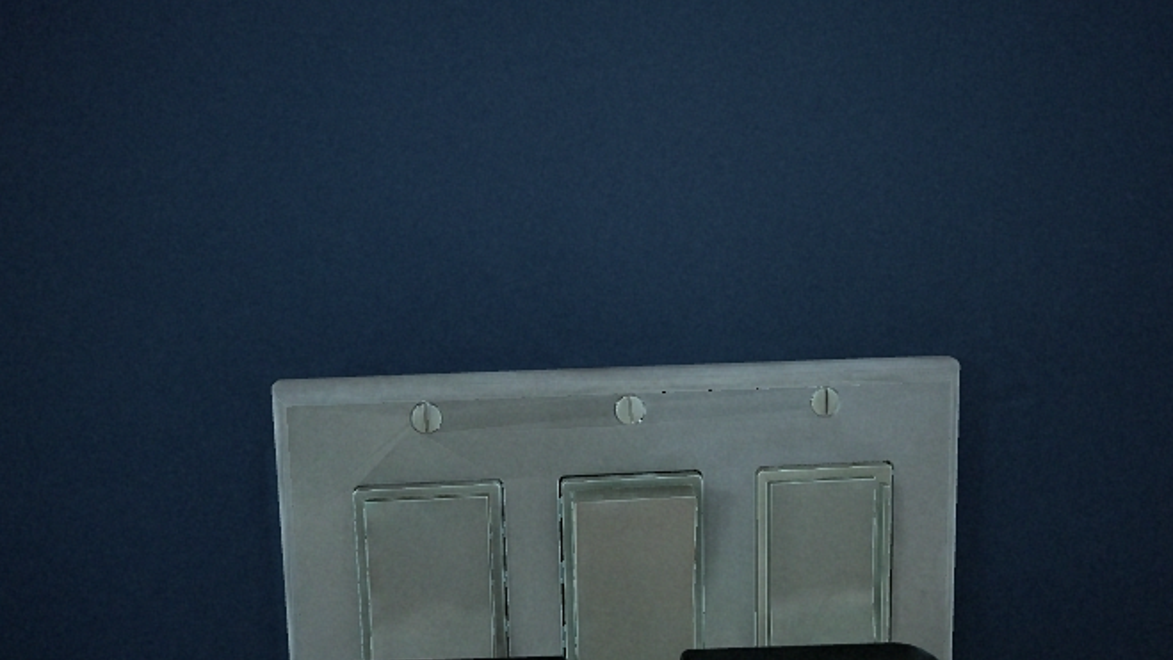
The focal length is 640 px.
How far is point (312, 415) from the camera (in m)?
0.142
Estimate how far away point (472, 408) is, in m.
0.144
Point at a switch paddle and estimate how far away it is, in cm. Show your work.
Position in the image: (408, 555)
Edges: (368, 580), (492, 575)
Size in pixels = √((492 - 368)² + (580 - 575)²) = 124 px
True size ≈ 2.8 cm
Distance from the camera = focal length × true size / size in pixels = 640 × 2.8 / 124 = 14.5 cm
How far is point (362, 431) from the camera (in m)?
0.143
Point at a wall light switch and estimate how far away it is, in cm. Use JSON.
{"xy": [885, 415], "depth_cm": 15.0}
